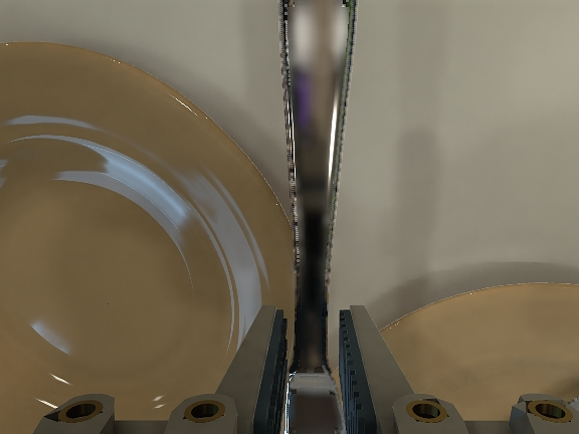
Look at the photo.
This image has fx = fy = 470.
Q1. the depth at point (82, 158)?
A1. 20.9 cm

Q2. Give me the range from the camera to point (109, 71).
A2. 18.1 cm

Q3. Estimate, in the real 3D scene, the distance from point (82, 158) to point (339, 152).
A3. 14.0 cm

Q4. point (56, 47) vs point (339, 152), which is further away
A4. point (56, 47)

